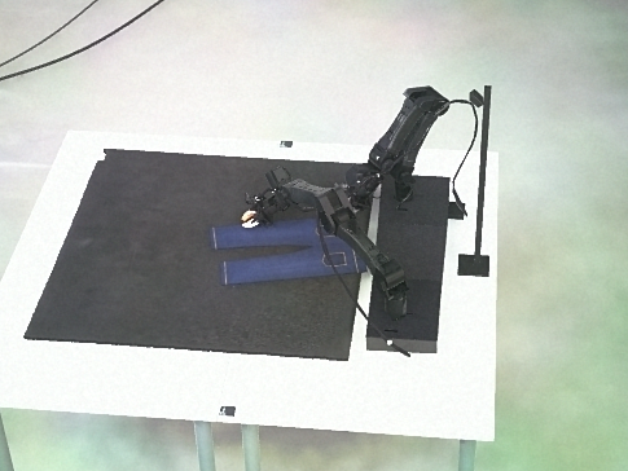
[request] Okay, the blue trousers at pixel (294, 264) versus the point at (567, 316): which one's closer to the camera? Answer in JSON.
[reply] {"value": "blue trousers at pixel (294, 264)"}
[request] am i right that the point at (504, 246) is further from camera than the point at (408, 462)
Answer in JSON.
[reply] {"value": true}
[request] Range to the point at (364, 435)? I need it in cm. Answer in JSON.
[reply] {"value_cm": 486}
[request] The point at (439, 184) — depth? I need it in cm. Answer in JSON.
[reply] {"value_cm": 470}
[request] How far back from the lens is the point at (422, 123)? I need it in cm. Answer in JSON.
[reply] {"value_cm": 448}
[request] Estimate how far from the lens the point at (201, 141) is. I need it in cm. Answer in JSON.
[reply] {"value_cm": 503}
